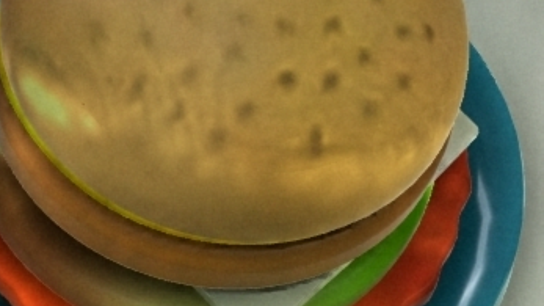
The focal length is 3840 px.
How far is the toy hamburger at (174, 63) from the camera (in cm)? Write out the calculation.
Real size ≈ 6.6 cm
Opposite edges: (3, 63), (468, 63)
Size in pixels = 468 - 3 = 465 px
Depth = focal length * real size / size in pixels = 3840 * 6.6 / 465 = 54.5 cm
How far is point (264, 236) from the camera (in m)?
0.54
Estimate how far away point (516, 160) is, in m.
0.59
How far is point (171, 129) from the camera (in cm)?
52.8
